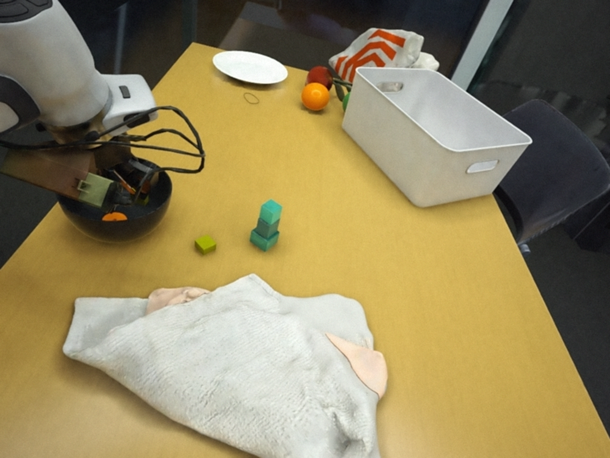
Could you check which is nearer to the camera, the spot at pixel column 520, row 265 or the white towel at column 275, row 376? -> The white towel at column 275, row 376
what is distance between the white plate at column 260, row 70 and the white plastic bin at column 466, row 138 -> 66.1 centimeters
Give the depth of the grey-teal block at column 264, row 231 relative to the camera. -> 67.0 centimeters
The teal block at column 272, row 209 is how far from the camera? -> 64.7 centimeters
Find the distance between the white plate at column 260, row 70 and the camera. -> 124.8 centimeters
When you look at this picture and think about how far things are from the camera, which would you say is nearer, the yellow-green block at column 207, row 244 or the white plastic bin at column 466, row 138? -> The yellow-green block
